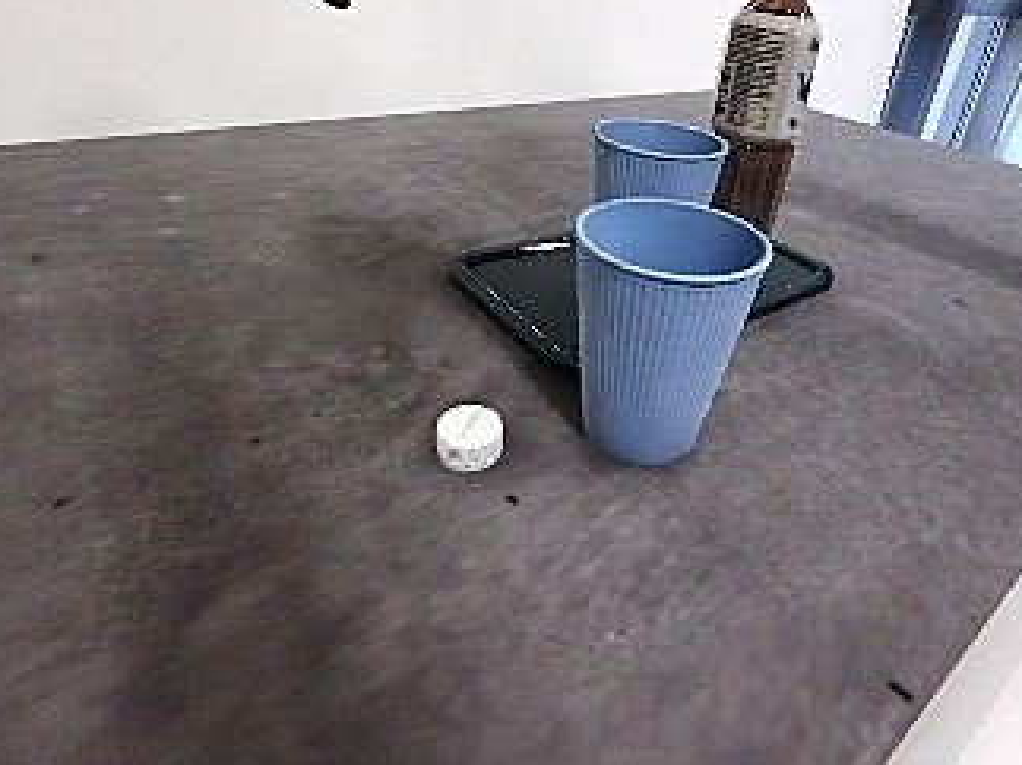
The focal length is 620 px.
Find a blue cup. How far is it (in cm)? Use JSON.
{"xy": [650, 314], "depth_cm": 23.6}
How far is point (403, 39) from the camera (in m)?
0.757
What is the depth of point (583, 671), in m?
0.207
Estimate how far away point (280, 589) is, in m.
0.222
